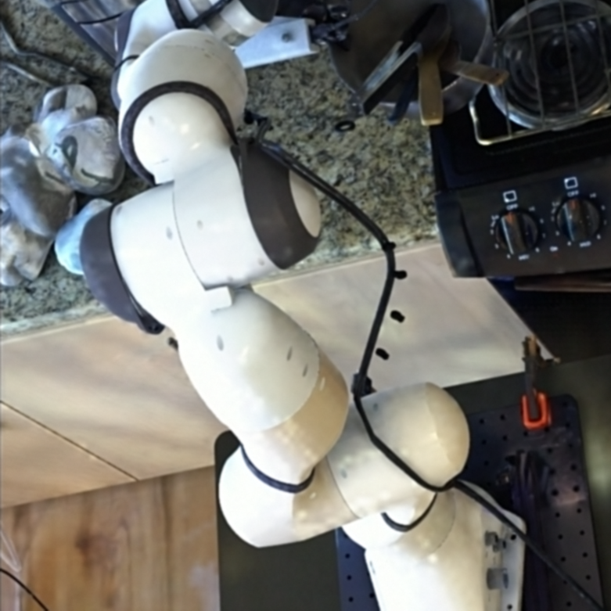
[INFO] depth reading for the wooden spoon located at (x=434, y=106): 2.2m
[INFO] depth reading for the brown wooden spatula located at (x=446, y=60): 2.4m
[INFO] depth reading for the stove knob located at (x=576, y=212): 2.4m
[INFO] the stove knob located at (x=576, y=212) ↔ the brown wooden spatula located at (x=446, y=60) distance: 0.2m
